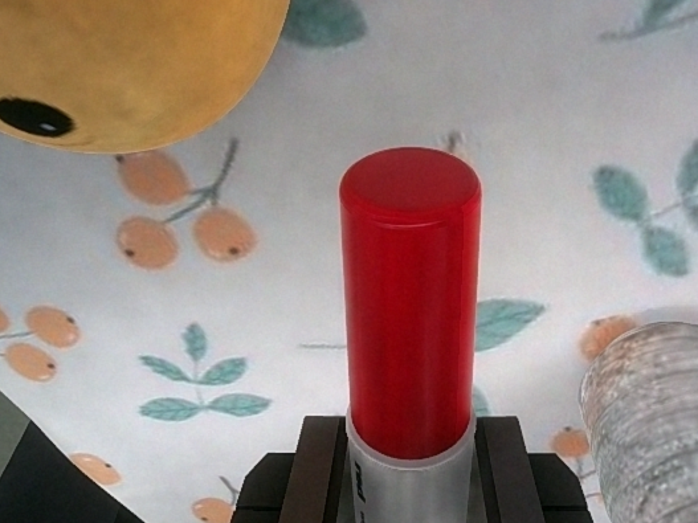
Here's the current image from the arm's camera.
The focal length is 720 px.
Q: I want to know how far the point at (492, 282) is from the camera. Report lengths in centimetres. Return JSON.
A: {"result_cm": 25.3}
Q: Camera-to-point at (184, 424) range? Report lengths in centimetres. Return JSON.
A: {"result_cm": 31.3}
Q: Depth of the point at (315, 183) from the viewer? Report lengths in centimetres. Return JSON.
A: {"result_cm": 23.3}
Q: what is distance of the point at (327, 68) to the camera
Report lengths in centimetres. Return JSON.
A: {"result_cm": 20.8}
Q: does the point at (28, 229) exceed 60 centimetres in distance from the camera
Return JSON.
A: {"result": false}
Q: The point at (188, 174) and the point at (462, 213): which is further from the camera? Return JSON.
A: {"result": "point at (188, 174)"}
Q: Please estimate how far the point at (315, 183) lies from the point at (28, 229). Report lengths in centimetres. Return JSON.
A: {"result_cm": 9.9}
